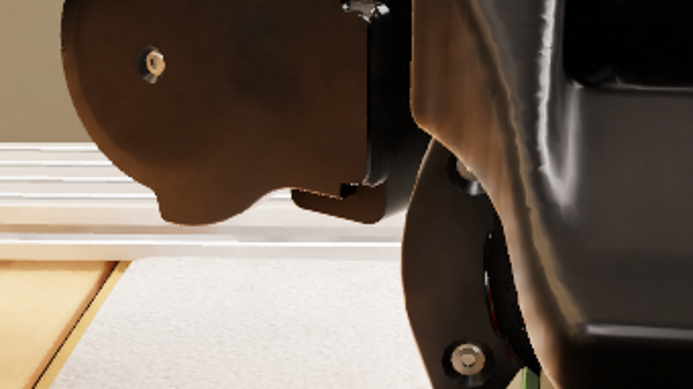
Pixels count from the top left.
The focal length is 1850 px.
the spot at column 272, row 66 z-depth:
0.306 m
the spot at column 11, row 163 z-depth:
0.679 m
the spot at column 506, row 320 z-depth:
0.228 m
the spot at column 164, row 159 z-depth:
0.325 m
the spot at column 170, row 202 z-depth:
0.329 m
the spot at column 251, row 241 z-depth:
0.628 m
